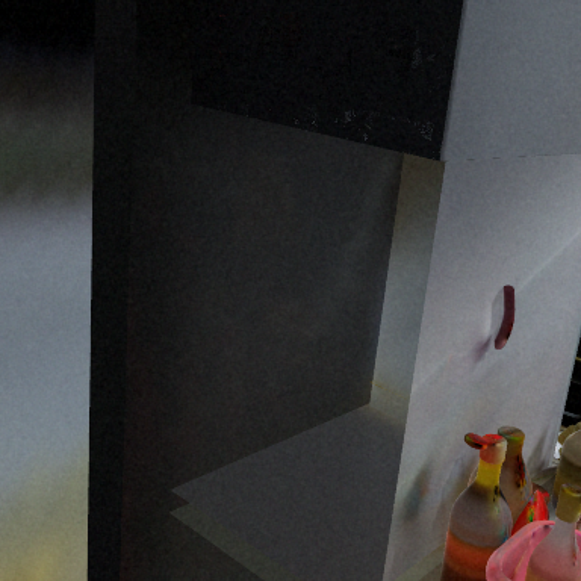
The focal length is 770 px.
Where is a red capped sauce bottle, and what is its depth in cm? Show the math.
Position in the image: (466, 554)
Opposite edges: (454, 505), (511, 514)
Apparent span = √((511 - 454)² + (514 - 505)²) = 58 px
True span ≈ 7.4 cm
Depth = focal length × true span / apparent span = 770 × 7.4 / 58 = 98.2 cm
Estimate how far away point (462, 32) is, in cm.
80.7
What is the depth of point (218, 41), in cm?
102.6
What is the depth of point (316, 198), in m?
1.344
